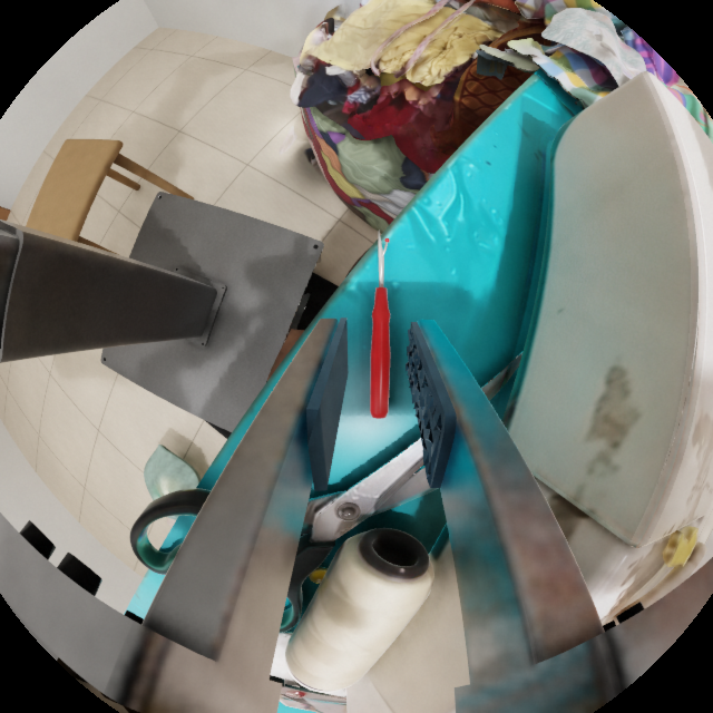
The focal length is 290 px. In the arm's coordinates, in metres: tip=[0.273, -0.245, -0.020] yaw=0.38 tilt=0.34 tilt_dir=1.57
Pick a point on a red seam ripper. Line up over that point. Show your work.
Red seam ripper: pixel (384, 314)
Where the gripper would land: (367, 342)
Error right in the image ~ 0.006 m
Error up in the image ~ 0.012 m
Image right, in the arm's axes = (cos(yaw), sin(yaw)) = (cos(0.38), sin(0.38)) = (0.929, 0.371)
Image up, in the arm's axes = (-sin(yaw), cos(yaw)) = (-0.371, 0.929)
Move = error right * image right + error up * image up = 0.006 * (0.929, 0.371) + 0.012 * (-0.371, 0.929) = (0.001, 0.013) m
New position = tip + move = (0.273, -0.245) + (0.001, 0.013) = (0.274, -0.232) m
Length of the move = sqrt(0.001**2 + 0.013**2) = 0.013 m
Lined up before moving (within 0.02 m)? 0.013 < 0.02, so yes
